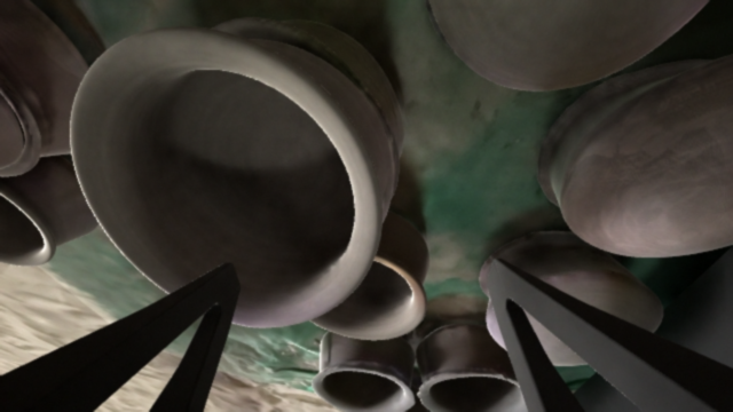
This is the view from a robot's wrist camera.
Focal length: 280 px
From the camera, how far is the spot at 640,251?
25.1 centimeters.
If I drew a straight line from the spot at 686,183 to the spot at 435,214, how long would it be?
22.3 centimeters.
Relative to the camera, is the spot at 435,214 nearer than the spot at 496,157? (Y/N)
N.
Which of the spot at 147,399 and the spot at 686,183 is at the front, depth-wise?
The spot at 686,183.
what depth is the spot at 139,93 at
13.7 centimeters.
